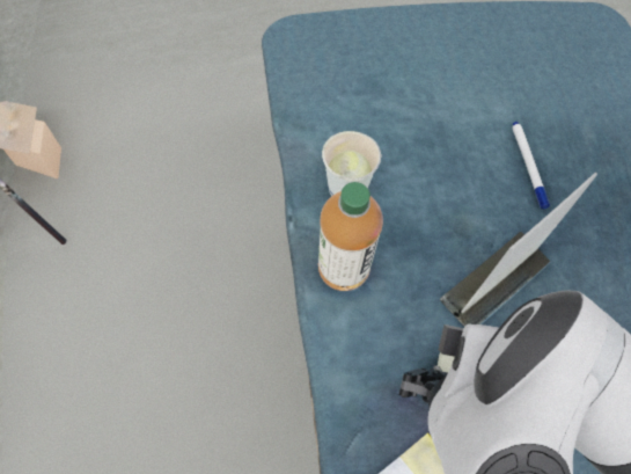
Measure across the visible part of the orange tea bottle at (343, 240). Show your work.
Actual size ≈ 6.3 cm
Edges: (319, 237), (376, 246)
Size in the image = √((376 − 319)² + (246 − 237)²) = 58 px
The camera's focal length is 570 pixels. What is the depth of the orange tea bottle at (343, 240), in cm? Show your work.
Distance from the camera = focal length × actual size / size in the image = 570 × 6.3 / 58 = 61.9 cm
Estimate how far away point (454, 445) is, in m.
0.379
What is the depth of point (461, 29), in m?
0.895
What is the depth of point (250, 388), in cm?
142.3
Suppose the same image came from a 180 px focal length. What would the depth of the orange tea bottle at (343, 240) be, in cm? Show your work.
Distance from the camera = focal length × actual size / size in the image = 180 × 6.3 / 58 = 19.6 cm
